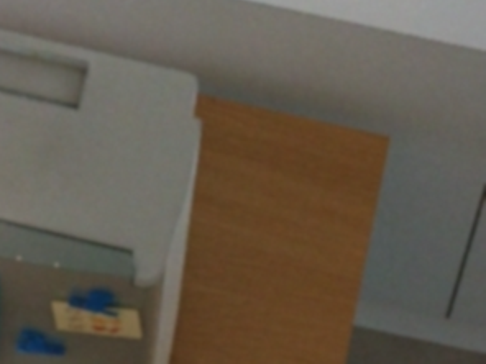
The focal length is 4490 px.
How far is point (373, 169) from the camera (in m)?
4.849
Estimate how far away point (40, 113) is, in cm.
426.5
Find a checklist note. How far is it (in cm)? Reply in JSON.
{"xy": [130, 323], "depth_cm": 430.2}
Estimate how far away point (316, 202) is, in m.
4.834
